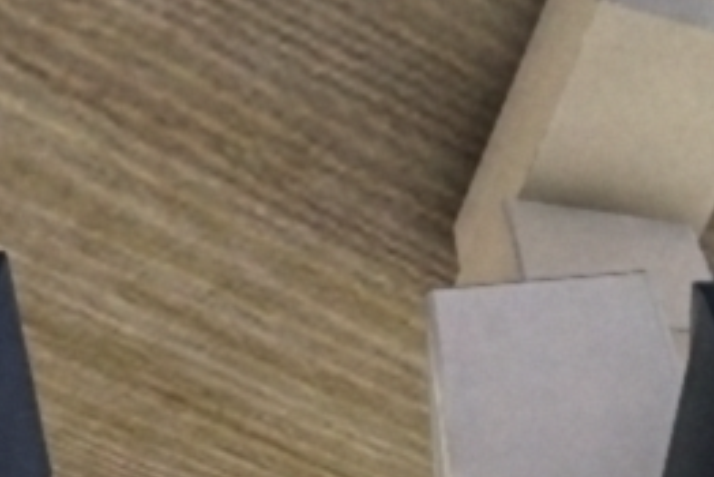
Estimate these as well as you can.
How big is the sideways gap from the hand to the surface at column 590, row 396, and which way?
The side offset from the fingertips to the surface at column 590, row 396 works out to 2.8 cm to the right.

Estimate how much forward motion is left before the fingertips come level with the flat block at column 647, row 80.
For the fingertips to be even with the flat block at column 647, row 80, the arm must advance 8.8 cm.

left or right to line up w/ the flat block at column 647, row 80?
In this image, the flat block at column 647, row 80 sits on the gripper's right.

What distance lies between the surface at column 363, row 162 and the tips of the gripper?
The surface at column 363, row 162 lies roughly 12.6 cm from the fingertips.

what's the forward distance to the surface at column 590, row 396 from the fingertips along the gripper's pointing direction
Along the tool axis, the surface at column 590, row 396 sits beyond the tool tip by 3.2 cm.

